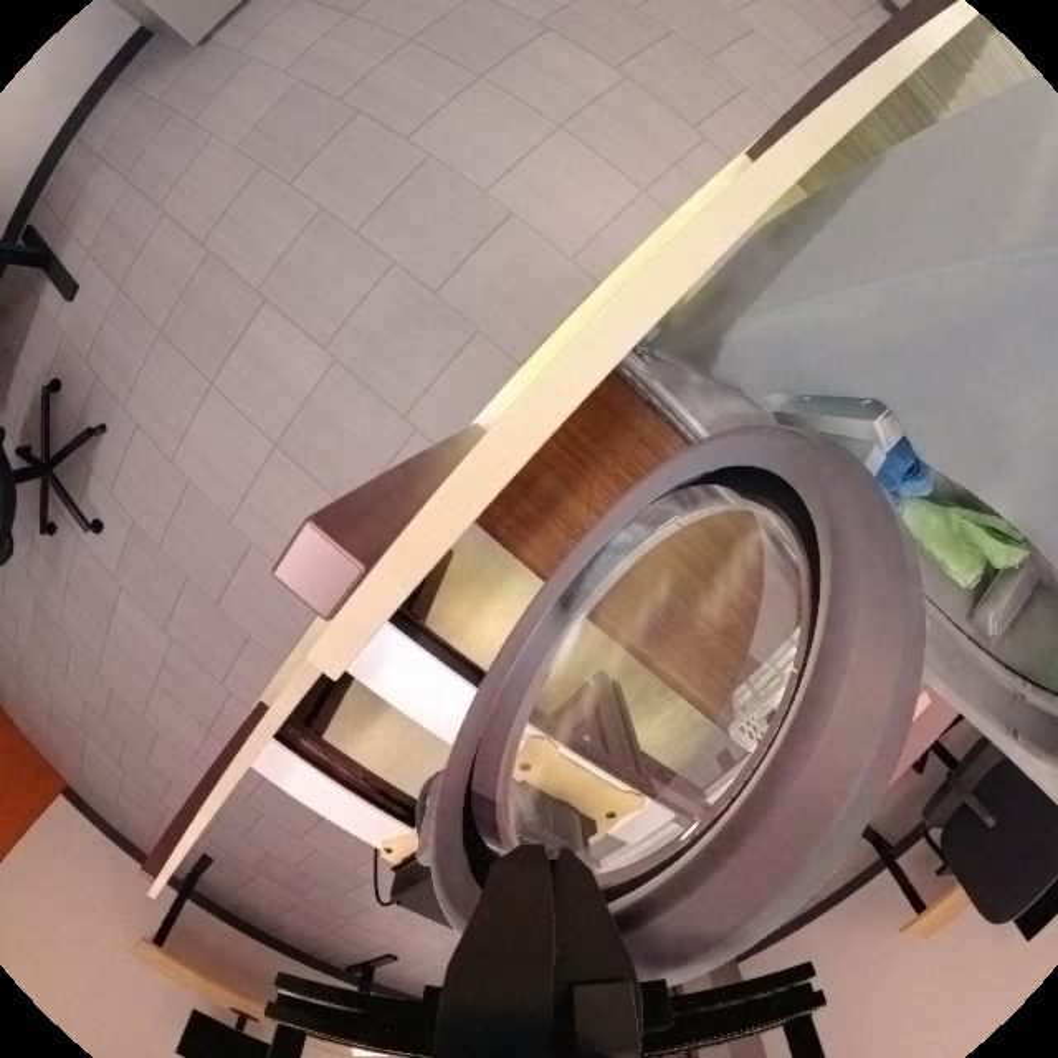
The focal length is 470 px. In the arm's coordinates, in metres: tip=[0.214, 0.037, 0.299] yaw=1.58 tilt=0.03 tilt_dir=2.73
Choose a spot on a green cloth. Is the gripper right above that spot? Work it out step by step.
Green cloth: pixel (971, 539)
Where the gripper would land: (526, 516)
Gap right in the picture ≈ 0.299 m
Gap up in the picture ≈ 0.027 m (measured in the arm's xy plane; from this camera angle, the point appears below the landing spot)
Picture right, in the arm's axes = (cos(yaw), sin(yaw)) = (cos(1.58), sin(1.58)) = (-0.009, 1.000)
Picture up, in the arm's axes = (-sin(yaw), cos(yaw)) = (-1.000, -0.009)
Move = gap right · picture right + gap up · picture up = 0.299 · (-0.009, 1.000) + 0.027 · (-1.000, -0.009) = (-0.030, 0.299) m
New position = tip + move = (0.214, 0.037) + (-0.030, 0.299) = (0.184, 0.336) m
Distance to move = √((-0.030)² + 0.299²) = 0.301 m
Lined up (within 0.02 m)? 0.301 ≥ 0.02, so no
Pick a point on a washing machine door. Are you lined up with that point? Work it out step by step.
Washing machine door: pixel (652, 625)
Where the gripper would land: (526, 516)
Gap right in the picture ≈ 0.050 m
Gap up in the picture ≈ 0.008 m (measured in the arm's xy plane; from this camera angle, the point appears below the landing spot)
Picture right, in the arm's axes = (cos(yaw), sin(yaw)) = (cos(1.58), sin(1.58)) = (-0.009, 1.000)
Picture up, in the arm's axes = (-sin(yaw), cos(yaw)) = (-1.000, -0.009)
Move = gap right · picture right + gap up · picture up = 0.050 · (-0.009, 1.000) + 0.008 · (-1.000, -0.009) = (-0.008, 0.050) m
New position = tip + move = (0.214, 0.037) + (-0.008, 0.050) = (0.206, 0.087) m
Distance to move = √((-0.008)² + 0.050²) = 0.051 m
Lined up (within 0.02 m)? 0.051 ≥ 0.02, so no
